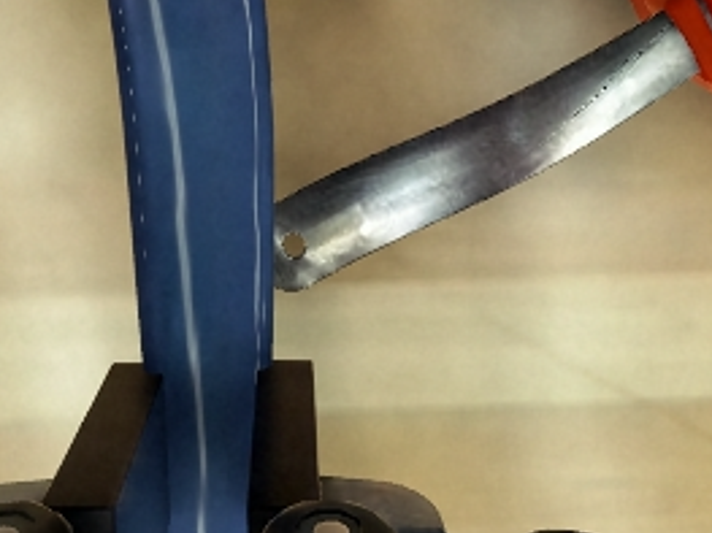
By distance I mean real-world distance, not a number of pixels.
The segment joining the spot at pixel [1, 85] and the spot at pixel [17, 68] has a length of 4 mm.
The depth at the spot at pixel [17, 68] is 173 mm.
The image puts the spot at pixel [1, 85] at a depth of 173 mm.
